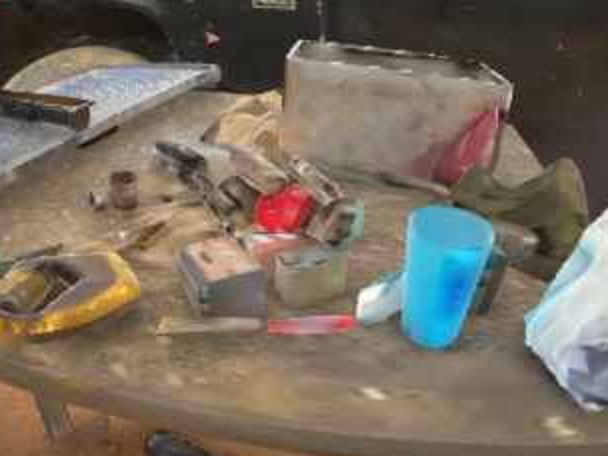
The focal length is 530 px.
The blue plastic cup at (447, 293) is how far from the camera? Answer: 15.4 in.
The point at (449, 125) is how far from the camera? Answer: 25.4 in.
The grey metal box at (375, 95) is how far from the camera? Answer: 25.1 in.
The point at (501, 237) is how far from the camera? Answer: 21.8 in.
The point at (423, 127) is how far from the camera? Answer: 25.6 in.
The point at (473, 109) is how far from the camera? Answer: 24.9 in.
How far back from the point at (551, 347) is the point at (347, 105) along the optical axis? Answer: 10.0 in.
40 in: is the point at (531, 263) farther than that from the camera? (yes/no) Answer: No.
